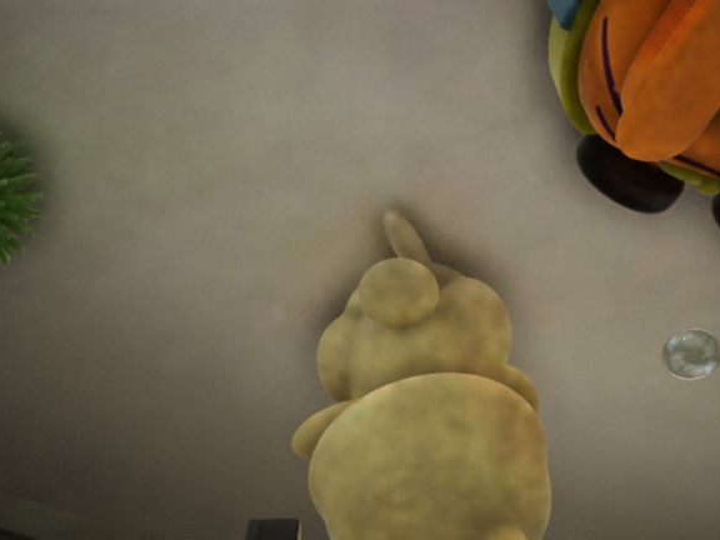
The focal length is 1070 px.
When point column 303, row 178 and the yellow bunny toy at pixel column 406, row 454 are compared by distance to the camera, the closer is the yellow bunny toy at pixel column 406, row 454.
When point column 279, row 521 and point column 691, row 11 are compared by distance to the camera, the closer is point column 279, row 521.
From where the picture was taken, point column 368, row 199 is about 30.0 centimetres away.
